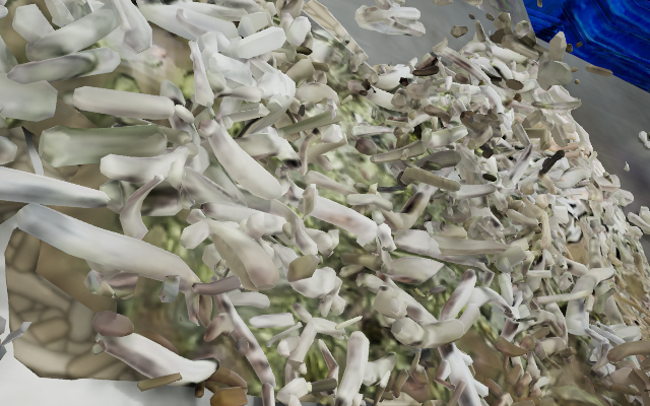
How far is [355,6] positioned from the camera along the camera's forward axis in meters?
0.594

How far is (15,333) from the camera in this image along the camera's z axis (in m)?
0.255

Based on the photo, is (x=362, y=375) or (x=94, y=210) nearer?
(x=94, y=210)

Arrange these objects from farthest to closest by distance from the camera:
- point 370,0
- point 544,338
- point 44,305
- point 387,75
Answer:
point 370,0 → point 387,75 → point 544,338 → point 44,305

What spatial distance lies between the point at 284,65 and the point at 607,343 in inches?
12.57

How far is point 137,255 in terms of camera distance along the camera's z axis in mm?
277

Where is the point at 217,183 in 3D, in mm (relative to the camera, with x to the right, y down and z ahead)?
(-56, -10, 333)

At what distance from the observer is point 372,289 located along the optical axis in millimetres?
401

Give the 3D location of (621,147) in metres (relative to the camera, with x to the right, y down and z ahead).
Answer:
(0.361, -0.067, 0.775)

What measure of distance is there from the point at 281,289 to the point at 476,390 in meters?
0.145

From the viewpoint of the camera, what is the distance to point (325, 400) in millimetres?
334

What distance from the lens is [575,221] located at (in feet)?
1.927

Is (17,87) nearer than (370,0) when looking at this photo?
Yes

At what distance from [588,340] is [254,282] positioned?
0.343 metres

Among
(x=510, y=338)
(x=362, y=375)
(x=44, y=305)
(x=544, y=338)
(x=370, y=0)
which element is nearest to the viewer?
(x=44, y=305)

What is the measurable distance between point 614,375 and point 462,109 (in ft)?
0.776

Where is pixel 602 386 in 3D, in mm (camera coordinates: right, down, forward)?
(211, 139, 484)

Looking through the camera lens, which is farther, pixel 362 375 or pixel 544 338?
pixel 544 338

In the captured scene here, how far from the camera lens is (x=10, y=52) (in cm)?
30.1

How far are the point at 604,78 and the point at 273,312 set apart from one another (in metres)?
0.698

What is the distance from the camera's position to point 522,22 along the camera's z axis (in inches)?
16.24

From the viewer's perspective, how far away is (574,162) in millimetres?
668

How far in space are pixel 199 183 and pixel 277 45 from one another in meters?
0.084
